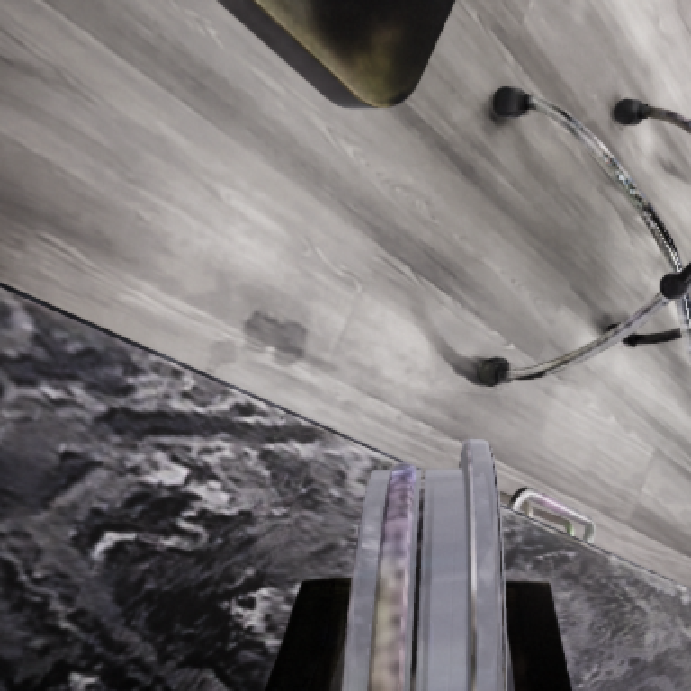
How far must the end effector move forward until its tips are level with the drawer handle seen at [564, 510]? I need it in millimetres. 400
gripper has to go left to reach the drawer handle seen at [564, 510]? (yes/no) No
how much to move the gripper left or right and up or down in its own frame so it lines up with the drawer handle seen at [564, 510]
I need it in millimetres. 76 right, 170 down
